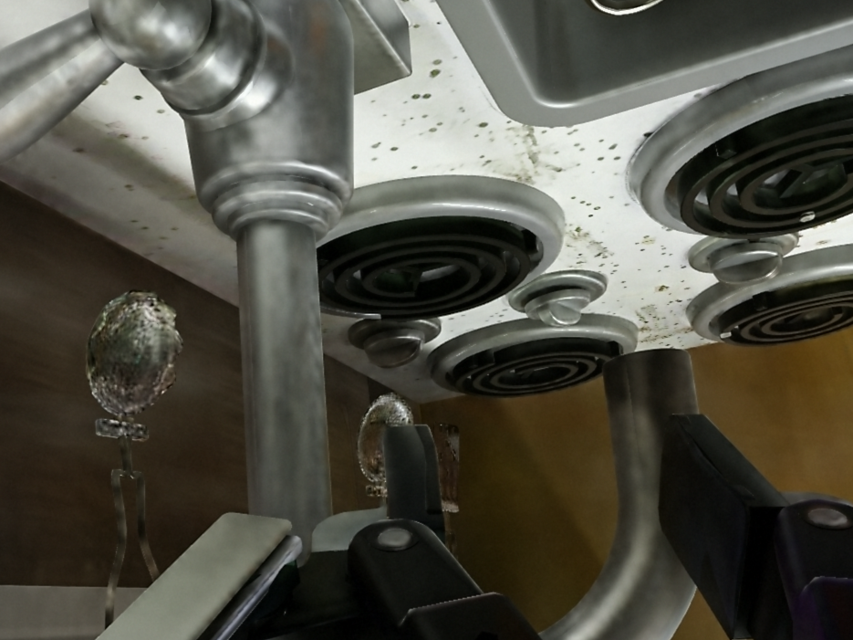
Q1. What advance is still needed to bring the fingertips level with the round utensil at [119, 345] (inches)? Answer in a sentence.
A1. The round utensil at [119, 345] lies ahead of the gripper tips, along the gripper axis, by 5.6 inches.

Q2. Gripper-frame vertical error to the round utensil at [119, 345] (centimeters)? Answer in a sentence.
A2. The up/down move of the end effector in its own frame that lines it up with the round utensil at [119, 345] is 2.4 centimeters down.

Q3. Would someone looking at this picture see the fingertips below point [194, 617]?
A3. No.

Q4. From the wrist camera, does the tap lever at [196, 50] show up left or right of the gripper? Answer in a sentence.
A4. Horizontally, the tap lever at [196, 50] is offset from the gripper to the left.

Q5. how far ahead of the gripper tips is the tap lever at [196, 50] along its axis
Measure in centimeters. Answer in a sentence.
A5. The axial distance from the jaws to the tap lever at [196, 50] is 6.9 centimeters.

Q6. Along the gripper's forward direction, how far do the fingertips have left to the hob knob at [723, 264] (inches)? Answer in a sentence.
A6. The hob knob at [723, 264] lies ahead of the gripper tips, along the gripper axis, by 12.4 inches.

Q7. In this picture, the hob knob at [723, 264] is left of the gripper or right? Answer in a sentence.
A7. From the hand's current position, the hob knob at [723, 264] is to the right.

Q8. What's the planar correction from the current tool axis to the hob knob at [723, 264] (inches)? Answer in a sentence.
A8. To line the gripper up with the hob knob at [723, 264] in its own frame, it should move 5.9 inches to the right and 1.7 inches down.

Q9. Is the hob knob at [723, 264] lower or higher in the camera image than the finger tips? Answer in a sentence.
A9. In the camera image, the hob knob at [723, 264] appears higher than the finger tips.

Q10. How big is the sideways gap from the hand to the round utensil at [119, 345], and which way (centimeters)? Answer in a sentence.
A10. In the left-right direction, the round utensil at [119, 345] is displaced from the claw by 10.8 centimeters to the left.

